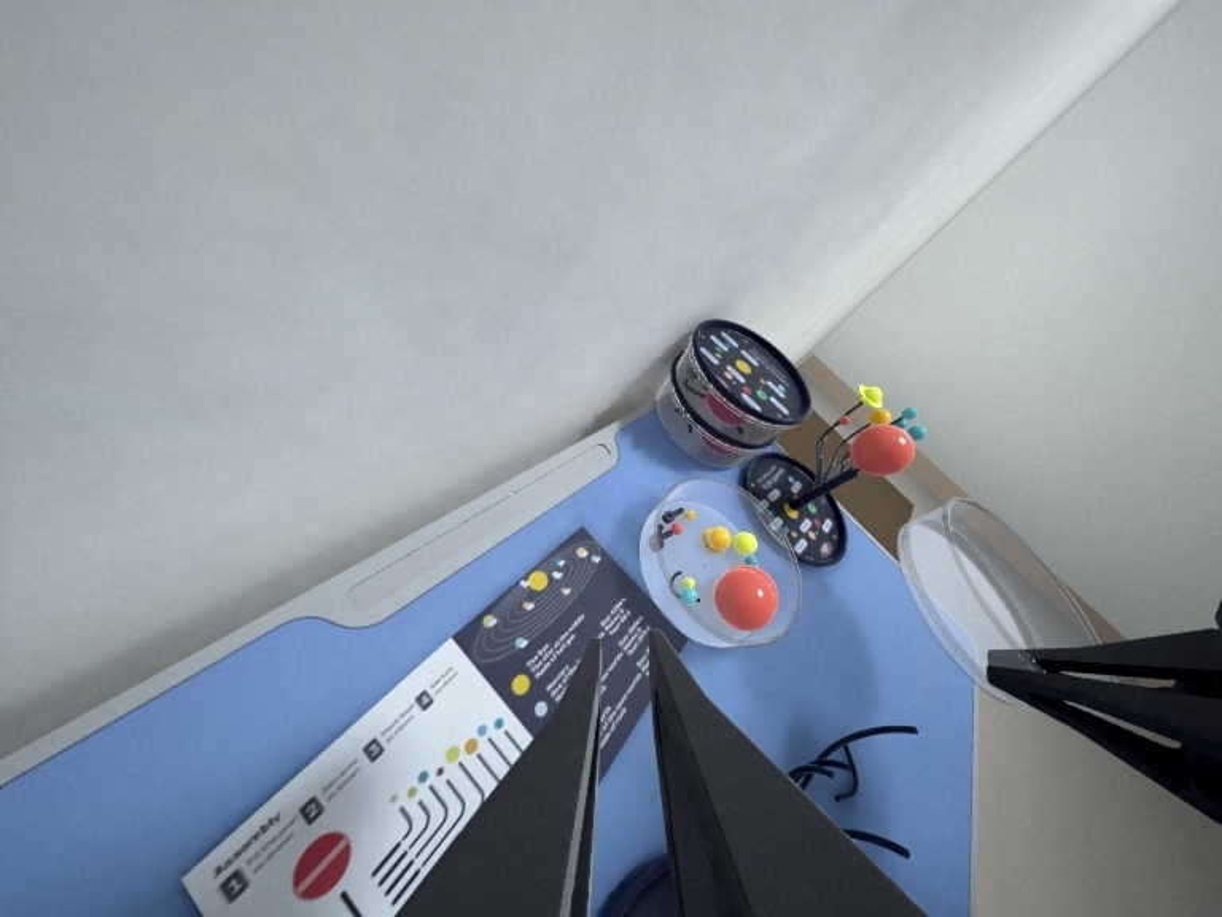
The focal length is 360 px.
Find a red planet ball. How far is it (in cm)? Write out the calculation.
Position in the image: (743, 596)
Edge pixels: (723, 620), (768, 576)
Size in pixels = √((768 - 723)² + (620 - 576)²) = 63 px
Real size ≈ 4.5 cm
Depth = focal length × real size / size in pixels = 360 × 4.5 / 63 = 25.7 cm
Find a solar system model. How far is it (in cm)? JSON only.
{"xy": [778, 483], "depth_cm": 37.9}
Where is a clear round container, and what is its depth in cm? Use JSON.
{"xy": [1001, 612], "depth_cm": 26.0}
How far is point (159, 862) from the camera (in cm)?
12.7
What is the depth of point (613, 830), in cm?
18.0
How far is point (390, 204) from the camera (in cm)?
9.6
